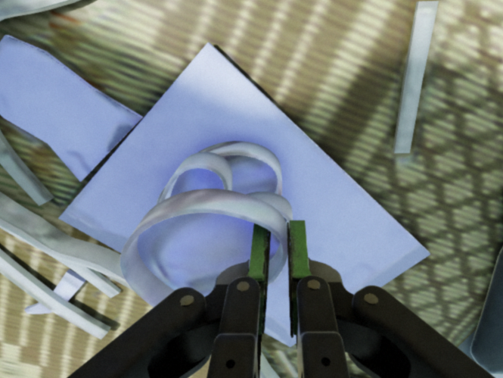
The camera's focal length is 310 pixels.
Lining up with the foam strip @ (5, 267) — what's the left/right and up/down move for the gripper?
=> left 20.9 centimeters; down 7.2 centimeters
